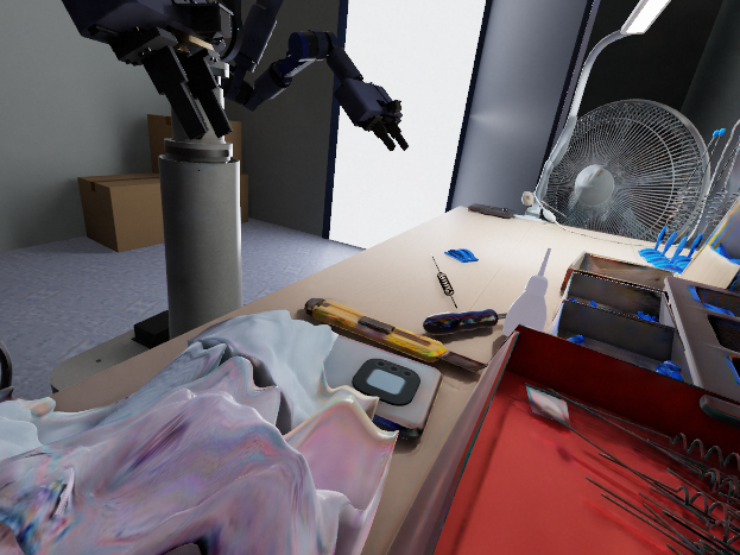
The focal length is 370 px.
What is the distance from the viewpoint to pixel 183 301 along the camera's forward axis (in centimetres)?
78.7

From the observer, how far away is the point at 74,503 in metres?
0.121

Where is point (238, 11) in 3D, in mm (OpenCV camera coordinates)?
(-261, -520, 686)

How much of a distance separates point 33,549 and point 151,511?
31 millimetres

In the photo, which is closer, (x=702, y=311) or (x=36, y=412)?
(x=36, y=412)

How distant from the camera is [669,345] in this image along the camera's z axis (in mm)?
379

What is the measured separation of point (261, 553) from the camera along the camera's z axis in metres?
0.108

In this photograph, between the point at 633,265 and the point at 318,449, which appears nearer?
the point at 318,449

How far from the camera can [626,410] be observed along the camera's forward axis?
29.7 cm

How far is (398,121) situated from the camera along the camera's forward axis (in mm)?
813

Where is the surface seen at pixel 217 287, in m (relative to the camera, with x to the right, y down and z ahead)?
(-0.342, 0.019, 0.797)

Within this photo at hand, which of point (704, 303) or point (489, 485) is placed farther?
point (704, 303)

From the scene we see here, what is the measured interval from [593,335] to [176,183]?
0.717 metres

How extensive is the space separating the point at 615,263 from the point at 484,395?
45.2 cm

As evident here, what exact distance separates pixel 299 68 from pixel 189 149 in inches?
13.70

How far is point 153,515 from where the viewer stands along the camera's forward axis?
120 millimetres

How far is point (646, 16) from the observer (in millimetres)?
656
